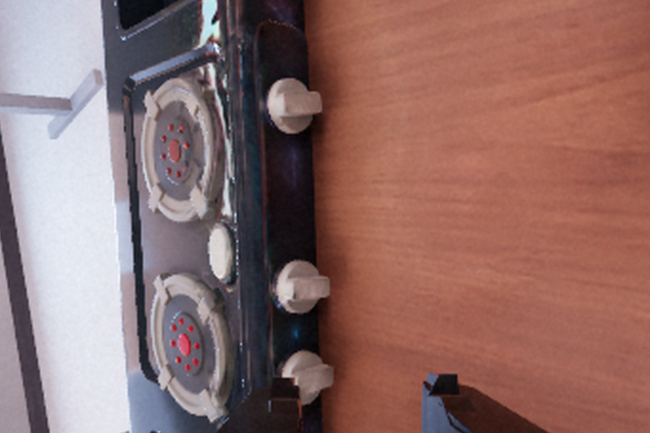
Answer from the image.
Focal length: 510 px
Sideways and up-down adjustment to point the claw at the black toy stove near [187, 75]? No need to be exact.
3 inches left and 5 inches up
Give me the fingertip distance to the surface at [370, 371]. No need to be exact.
~5 inches
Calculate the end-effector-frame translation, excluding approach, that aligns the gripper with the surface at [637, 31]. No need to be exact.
4 inches right and 4 inches up
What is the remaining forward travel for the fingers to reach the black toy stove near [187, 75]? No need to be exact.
~6 inches
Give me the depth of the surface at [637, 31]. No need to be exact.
~6 inches
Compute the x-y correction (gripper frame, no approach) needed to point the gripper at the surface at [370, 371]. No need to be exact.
1 inch right and 1 inch down
